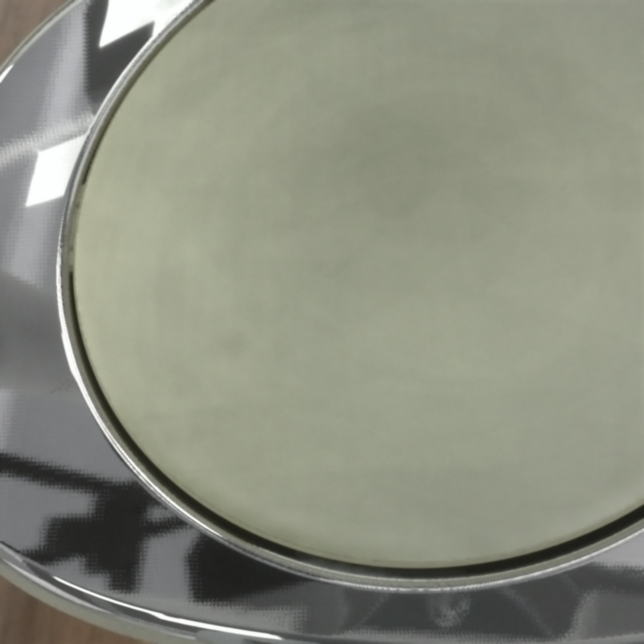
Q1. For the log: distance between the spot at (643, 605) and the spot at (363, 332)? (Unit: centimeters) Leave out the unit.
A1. 4

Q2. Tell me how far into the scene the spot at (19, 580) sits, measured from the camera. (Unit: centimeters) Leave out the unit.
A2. 7

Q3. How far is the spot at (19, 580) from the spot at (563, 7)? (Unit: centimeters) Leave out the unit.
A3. 11

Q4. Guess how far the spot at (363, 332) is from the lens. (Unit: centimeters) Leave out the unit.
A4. 6

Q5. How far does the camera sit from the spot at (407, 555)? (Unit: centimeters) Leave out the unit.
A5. 6

